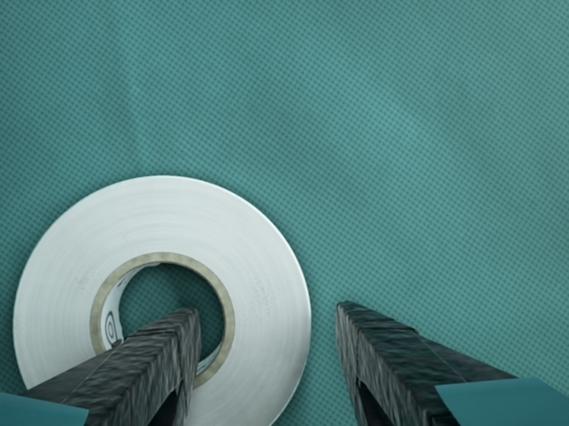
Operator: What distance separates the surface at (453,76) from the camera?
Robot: 18.5 centimetres
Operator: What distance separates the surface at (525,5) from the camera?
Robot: 18.6 centimetres
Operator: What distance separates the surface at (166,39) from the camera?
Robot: 18.3 centimetres
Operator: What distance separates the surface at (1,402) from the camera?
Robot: 8.9 centimetres
